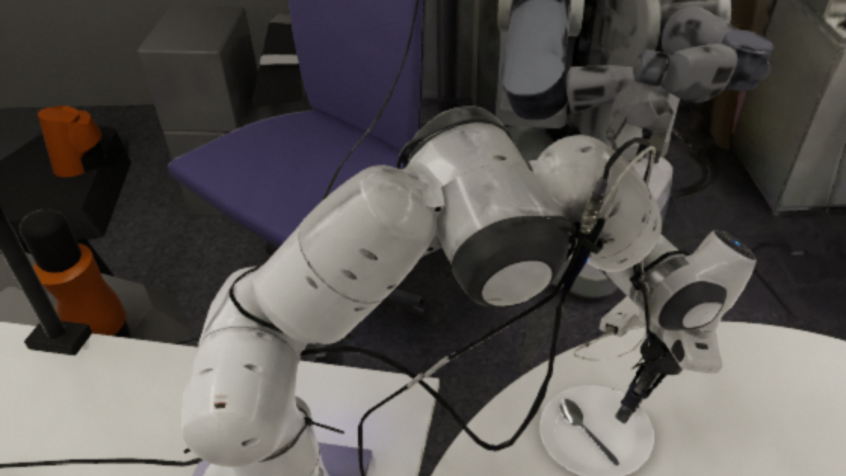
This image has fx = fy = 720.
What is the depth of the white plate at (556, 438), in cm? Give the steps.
True span ≈ 19.1 cm
Edges: (539, 432), (654, 432)
Span in pixels = 654 - 539 = 115 px
Distance = focal length * true span / span in pixels = 720 * 19.1 / 115 = 119.6 cm
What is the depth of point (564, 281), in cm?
69.6
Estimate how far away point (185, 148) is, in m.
2.521
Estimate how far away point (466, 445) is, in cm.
119.7
